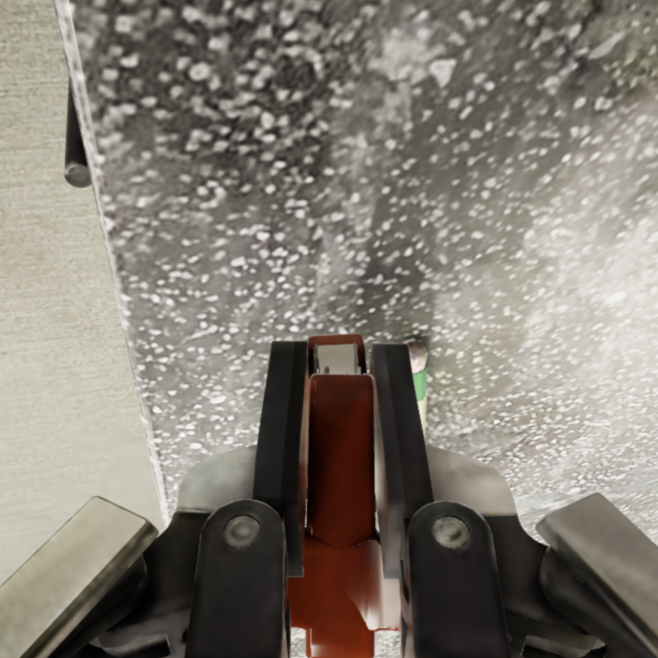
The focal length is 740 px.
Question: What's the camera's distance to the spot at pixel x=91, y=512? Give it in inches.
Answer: 4.0

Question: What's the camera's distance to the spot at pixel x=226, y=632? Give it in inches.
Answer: 3.6

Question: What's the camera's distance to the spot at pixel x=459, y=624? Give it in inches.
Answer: 3.6

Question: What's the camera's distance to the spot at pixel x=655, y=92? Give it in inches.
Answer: 6.1

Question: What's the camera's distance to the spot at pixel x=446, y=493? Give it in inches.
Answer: 4.5

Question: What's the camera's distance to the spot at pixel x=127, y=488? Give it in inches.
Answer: 71.3

